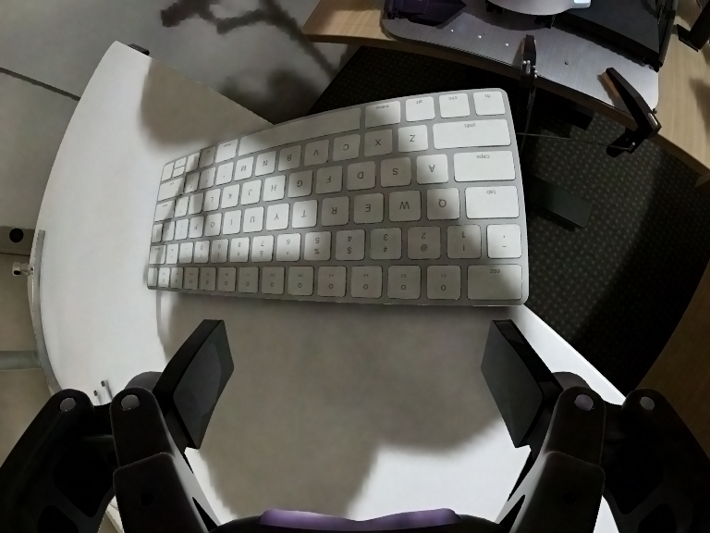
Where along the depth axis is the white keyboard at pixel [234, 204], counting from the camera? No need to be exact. The camera is 8 inches from the white keyboard at pixel [234, 204].
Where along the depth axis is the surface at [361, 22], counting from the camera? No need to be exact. The camera is 15 inches from the surface at [361, 22].
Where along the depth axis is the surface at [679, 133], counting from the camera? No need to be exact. The camera is 8 inches from the surface at [679, 133].
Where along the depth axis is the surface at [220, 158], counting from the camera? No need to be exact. The camera is 8 inches from the surface at [220, 158].
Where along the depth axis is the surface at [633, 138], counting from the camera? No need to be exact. The camera is 10 inches from the surface at [633, 138].
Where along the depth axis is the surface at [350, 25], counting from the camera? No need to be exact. The camera is 16 inches from the surface at [350, 25].
